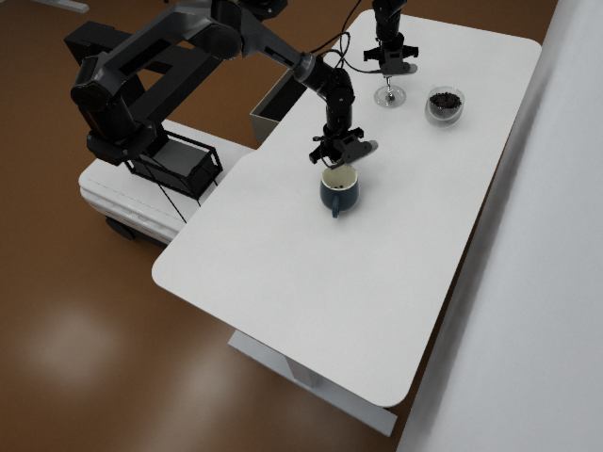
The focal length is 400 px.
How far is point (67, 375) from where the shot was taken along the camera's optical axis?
1540 millimetres

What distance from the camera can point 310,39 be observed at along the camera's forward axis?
266.7 cm

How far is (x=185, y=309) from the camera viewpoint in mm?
1651

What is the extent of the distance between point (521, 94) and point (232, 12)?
2.771 feet

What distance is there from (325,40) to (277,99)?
0.801 m

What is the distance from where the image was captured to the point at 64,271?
180.6 cm

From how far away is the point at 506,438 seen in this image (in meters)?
0.330

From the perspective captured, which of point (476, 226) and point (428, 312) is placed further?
point (476, 226)

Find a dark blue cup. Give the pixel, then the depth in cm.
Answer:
[342,198], 88.2 cm

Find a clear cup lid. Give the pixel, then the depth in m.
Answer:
(380, 99), 1.117 m

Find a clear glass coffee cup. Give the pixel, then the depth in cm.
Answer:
(445, 118), 100.9 cm

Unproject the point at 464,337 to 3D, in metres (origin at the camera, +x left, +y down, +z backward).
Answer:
(-0.323, 0.221, -0.787)

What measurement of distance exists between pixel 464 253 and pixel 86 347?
1598 mm

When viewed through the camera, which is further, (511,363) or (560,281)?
(511,363)

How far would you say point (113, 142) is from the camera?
84.9 centimetres

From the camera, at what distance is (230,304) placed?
83.1cm

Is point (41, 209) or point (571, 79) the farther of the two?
point (41, 209)

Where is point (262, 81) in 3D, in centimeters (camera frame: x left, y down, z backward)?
(24.1, -89.2, -245.7)

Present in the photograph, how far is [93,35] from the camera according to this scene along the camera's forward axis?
1.161m

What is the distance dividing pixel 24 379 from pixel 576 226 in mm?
1870
